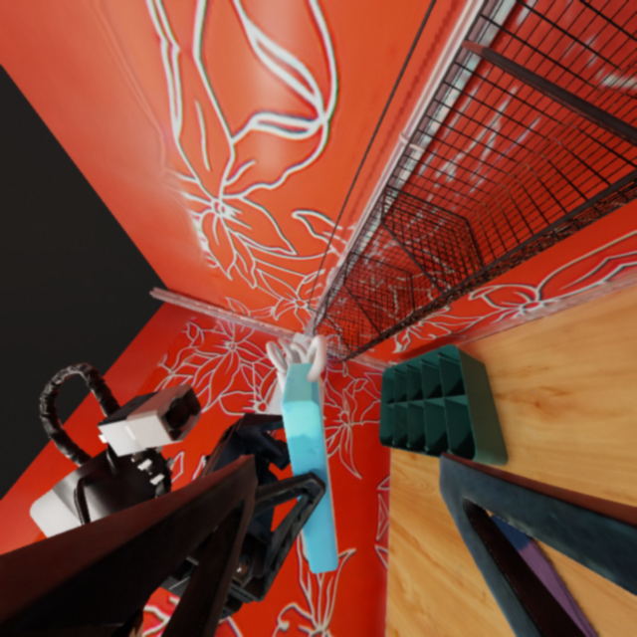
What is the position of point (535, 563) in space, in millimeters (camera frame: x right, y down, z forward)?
(310, 350, 264)

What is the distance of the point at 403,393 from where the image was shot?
586mm

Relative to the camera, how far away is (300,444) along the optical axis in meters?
0.114

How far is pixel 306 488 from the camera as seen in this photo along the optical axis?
11.8cm

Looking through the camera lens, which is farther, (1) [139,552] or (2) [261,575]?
(2) [261,575]

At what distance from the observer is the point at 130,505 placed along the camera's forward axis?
15.3 centimetres

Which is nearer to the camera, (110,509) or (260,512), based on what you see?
(260,512)

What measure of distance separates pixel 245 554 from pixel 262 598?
0.083ft

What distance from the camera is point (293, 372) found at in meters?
0.137

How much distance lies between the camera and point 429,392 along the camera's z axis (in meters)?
0.476

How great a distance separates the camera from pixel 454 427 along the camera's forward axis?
0.385 meters

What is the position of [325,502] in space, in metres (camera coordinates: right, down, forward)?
(0.005, 0.127, 0.128)

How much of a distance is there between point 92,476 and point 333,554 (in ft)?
0.664

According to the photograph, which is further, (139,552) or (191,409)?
(191,409)

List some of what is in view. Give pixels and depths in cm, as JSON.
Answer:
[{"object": "dark green compartment box", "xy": [460, 417], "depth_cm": 40.0}, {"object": "black wire basket", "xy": [548, 91], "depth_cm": 8.6}, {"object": "light blue block", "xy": [301, 378], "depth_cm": 13.0}]

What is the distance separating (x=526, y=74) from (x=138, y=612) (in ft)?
1.608

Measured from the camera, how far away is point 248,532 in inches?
4.77

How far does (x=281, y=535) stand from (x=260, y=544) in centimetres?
2.0
